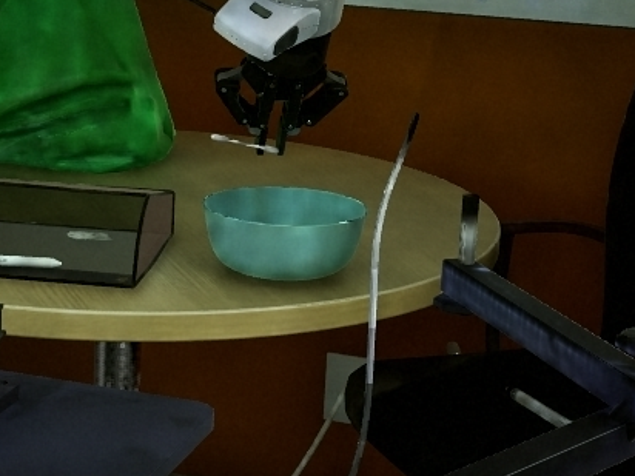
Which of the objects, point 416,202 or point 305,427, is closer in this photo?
point 416,202

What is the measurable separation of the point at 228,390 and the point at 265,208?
3.248 ft

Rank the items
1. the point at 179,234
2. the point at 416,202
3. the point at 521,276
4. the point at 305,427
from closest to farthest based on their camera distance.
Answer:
1. the point at 179,234
2. the point at 416,202
3. the point at 521,276
4. the point at 305,427

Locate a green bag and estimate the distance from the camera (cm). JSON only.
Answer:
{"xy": [42, 53], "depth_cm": 193.5}

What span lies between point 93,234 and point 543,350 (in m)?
0.913

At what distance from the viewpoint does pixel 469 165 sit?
7.956ft

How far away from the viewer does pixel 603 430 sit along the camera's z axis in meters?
0.789

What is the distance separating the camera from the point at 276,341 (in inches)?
102.01

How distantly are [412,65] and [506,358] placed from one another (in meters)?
0.504

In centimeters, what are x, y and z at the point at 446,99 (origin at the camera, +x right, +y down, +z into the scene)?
(19.6, -21.2, 241.2)

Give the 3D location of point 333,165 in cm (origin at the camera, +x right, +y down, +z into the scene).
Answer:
(2.2, -9.9, 215.5)

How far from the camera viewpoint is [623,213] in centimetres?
221.2

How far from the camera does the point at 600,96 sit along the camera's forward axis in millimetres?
2341

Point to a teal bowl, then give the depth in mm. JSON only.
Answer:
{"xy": [278, 227], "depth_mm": 1536}

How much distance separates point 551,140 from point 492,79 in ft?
0.417

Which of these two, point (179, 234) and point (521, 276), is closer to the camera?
point (179, 234)

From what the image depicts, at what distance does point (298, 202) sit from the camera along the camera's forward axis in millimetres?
1697

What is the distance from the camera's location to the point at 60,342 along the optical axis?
2718mm

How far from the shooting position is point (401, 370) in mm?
2097
